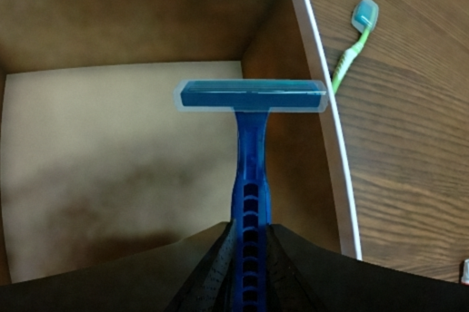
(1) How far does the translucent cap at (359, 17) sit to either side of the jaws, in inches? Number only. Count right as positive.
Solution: +3.8
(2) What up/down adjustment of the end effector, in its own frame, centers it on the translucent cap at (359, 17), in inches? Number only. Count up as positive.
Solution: +4.0
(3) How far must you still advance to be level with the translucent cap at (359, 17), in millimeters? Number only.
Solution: 190
